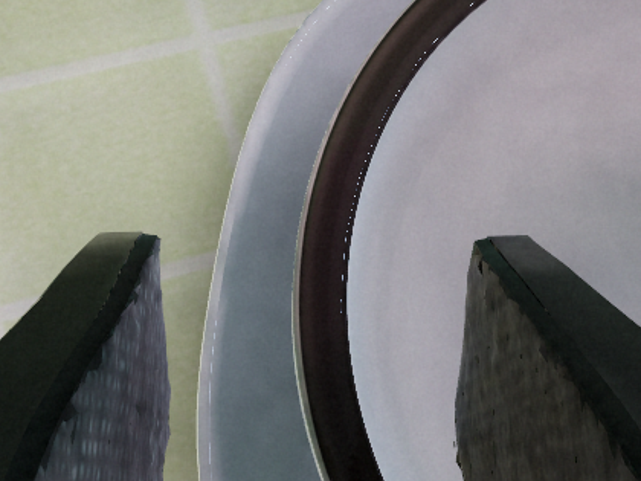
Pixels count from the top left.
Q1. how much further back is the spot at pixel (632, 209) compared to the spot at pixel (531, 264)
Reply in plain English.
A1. Around 81 millimetres, I think.

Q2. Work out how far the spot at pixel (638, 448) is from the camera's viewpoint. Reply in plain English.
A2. The depth is 63 millimetres.

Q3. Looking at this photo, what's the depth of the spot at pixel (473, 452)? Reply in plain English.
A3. Maybe 98 millimetres.

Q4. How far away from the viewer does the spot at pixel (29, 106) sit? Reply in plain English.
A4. About 182 millimetres from the camera.

